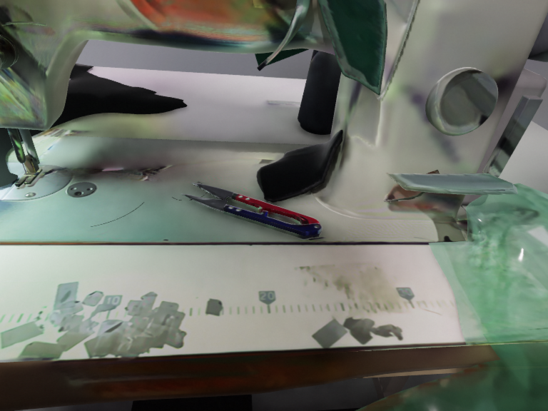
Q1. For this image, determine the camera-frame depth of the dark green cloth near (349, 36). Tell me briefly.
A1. Approximately 8.6 inches.

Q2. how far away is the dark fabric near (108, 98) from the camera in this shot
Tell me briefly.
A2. The depth is 18.9 inches.

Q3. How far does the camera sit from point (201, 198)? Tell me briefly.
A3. It's 12.8 inches away.

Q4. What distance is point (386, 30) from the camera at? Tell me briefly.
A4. About 8.6 inches.

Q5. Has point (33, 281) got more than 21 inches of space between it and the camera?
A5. No

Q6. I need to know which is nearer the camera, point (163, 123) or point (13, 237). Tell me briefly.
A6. Point (13, 237) is closest.

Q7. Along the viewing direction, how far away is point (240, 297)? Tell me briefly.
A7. Its depth is about 9.6 inches.

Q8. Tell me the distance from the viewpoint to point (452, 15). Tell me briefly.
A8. About 9.5 inches from the camera.

